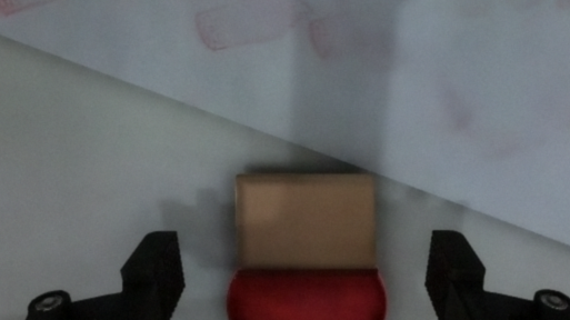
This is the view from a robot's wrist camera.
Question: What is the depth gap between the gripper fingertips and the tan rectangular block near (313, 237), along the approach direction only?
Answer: 2.0 centimeters.

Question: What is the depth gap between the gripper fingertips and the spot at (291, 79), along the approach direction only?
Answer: 4.5 centimeters.

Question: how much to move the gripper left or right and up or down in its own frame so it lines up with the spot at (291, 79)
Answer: Left 0.5 centimeters, up 4.1 centimeters.

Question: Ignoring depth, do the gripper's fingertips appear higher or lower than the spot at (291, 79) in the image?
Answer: Lower.

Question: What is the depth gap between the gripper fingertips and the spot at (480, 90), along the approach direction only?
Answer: 4.5 centimeters.

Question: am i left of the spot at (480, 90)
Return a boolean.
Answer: True

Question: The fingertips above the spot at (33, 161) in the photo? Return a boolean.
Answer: False.

